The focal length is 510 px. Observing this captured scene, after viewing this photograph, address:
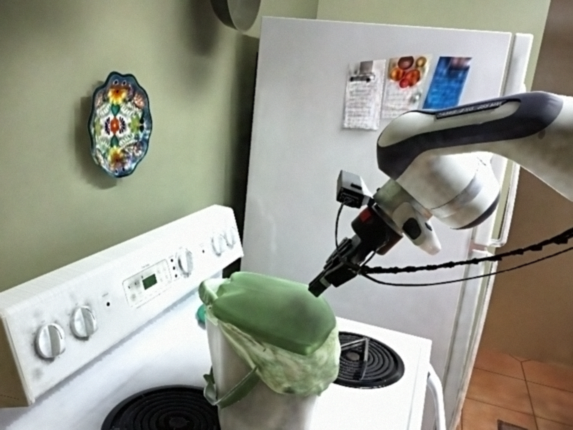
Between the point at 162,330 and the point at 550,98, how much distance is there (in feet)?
3.082

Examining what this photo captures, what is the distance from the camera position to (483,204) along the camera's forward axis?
0.658 metres

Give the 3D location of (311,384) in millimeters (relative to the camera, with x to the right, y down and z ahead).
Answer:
(36, 246, 737)

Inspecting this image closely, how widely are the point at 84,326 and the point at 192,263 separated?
33.5cm

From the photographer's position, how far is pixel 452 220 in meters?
0.679

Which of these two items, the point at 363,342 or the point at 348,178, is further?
the point at 363,342

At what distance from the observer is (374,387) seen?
3.479 feet

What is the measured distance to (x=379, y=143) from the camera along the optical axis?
0.673 meters

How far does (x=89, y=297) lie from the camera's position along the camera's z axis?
33.72 inches

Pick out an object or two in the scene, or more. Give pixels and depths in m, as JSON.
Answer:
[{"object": "stove knob", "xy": [45, 340], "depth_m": 0.747}, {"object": "oven door handle", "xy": [439, 413], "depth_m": 1.106}, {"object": "refrigerator door", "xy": [462, 346], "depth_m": 1.500}, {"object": "pale green liner bag", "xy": [290, 369], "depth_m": 0.717}]

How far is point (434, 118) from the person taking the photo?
24.21 inches

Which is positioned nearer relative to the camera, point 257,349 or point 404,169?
point 404,169

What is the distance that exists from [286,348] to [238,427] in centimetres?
18.6

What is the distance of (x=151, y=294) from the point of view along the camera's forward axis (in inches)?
39.74

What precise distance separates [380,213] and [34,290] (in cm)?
54.4

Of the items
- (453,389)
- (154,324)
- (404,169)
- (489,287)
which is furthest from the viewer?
(453,389)

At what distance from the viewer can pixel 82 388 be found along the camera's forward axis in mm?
919

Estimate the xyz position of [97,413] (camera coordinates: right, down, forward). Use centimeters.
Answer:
(-33.2, 34.8, 89.1)
